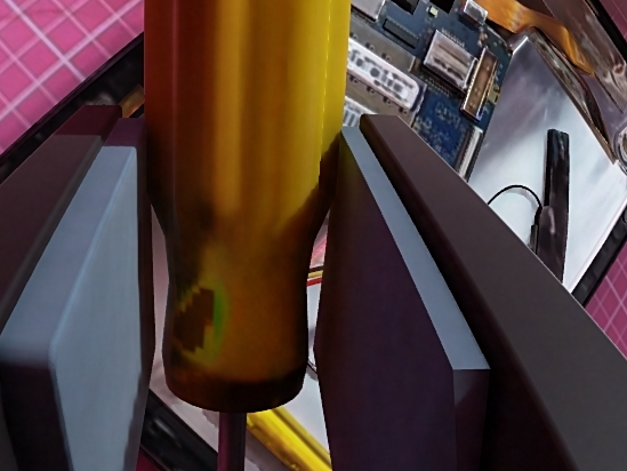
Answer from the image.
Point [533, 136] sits 21.1 cm from the camera.
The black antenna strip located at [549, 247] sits 20.8 cm from the camera.
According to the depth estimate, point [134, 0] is 16.8 cm from the camera.
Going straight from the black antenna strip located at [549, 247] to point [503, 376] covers 19.3 cm.
